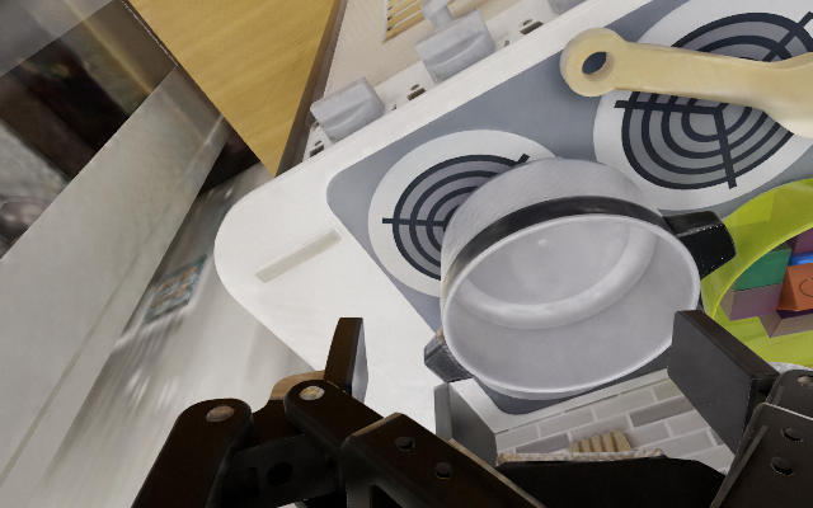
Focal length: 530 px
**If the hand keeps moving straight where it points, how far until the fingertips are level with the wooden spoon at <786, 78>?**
9.6 centimeters

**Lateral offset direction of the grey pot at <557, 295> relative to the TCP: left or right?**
right

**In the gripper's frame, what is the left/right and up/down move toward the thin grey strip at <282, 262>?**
10.6 centimeters to the left and 2.6 centimeters down

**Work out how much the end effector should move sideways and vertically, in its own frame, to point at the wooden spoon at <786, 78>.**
13.6 centimeters to the right and 7.5 centimeters up

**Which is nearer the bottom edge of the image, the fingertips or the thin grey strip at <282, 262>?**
the fingertips

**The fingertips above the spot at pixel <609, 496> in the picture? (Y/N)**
Y

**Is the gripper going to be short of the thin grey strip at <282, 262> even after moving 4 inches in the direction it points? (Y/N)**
Y

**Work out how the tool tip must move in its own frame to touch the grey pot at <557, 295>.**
6.1 centimeters to the right, 5.3 centimeters down and 15.8 centimeters forward

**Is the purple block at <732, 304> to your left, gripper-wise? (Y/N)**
N

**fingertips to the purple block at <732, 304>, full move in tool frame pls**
15.3 centimeters to the right, 4.7 centimeters down and 13.0 centimeters forward

